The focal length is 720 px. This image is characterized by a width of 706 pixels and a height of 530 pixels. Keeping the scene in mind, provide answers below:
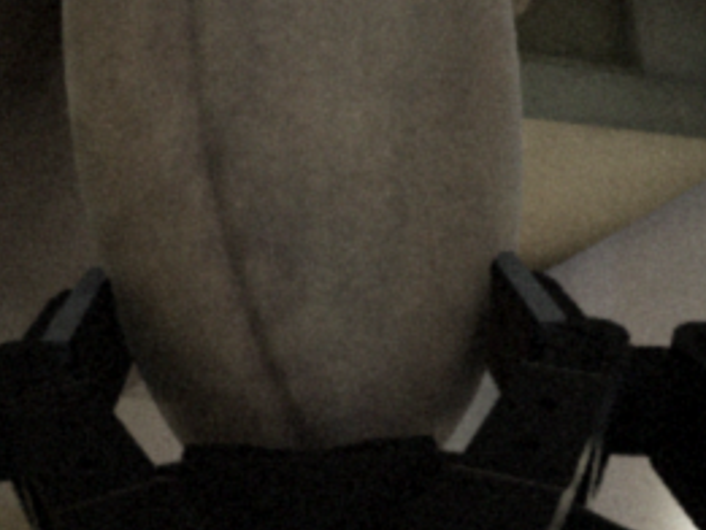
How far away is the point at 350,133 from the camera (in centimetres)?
11.4

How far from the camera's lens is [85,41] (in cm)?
13.3

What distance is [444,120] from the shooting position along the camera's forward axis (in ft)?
0.421

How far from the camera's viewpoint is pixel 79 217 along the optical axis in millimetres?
404

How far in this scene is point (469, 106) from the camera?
136mm

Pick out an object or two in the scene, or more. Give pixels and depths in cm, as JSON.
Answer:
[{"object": "beige pillow", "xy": [339, 147], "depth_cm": 11.3}]

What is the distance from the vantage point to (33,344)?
10.6cm

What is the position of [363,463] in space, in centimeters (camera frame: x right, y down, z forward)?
(0.1, 2.3, 8.3)

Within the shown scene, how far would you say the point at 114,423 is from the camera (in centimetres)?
7.9

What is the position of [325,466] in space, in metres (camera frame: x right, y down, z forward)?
(-0.003, 0.024, 0.082)

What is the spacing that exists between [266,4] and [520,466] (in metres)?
0.086

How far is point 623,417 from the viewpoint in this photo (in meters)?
0.106
